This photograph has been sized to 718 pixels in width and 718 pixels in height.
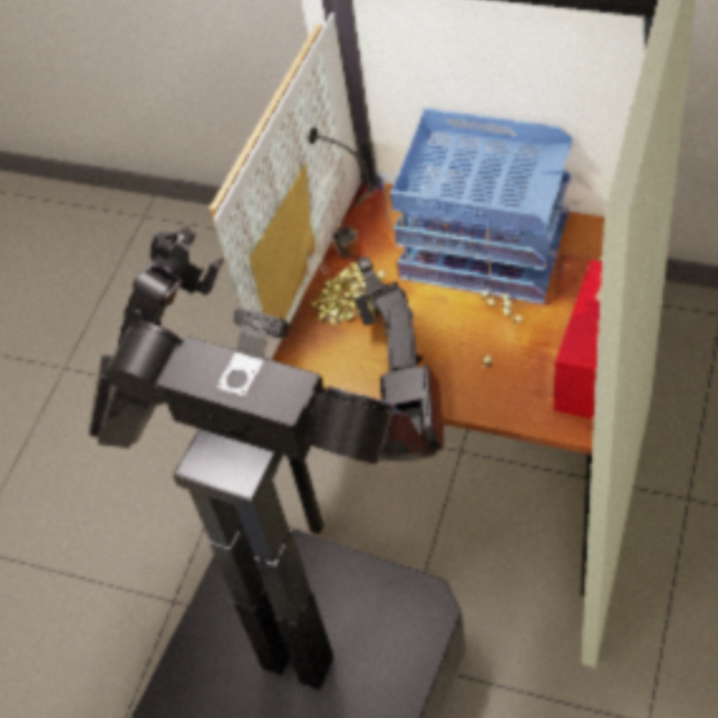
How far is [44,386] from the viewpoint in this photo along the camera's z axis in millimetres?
3828

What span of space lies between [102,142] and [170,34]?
0.616 m

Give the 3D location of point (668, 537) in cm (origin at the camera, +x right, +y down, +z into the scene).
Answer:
(77.8, 44.7, 334.1)

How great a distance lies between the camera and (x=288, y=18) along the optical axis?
340.1cm

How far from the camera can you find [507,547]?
3375 millimetres

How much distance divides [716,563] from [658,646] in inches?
10.54

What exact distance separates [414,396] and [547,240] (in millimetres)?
509

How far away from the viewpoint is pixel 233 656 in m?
3.027

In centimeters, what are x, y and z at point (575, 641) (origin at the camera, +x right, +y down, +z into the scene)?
(52.1, 67.7, 321.6)

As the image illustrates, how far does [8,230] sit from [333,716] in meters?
2.051

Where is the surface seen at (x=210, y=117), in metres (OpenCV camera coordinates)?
(-0.438, -0.712, 3.826)

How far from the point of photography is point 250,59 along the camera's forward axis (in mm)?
3571

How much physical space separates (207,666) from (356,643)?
341 mm

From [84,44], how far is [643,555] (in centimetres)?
208.9

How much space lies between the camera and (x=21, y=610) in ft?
11.241

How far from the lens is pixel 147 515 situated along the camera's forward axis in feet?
11.633

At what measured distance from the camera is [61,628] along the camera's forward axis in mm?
3385

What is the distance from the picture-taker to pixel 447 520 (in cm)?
343.8
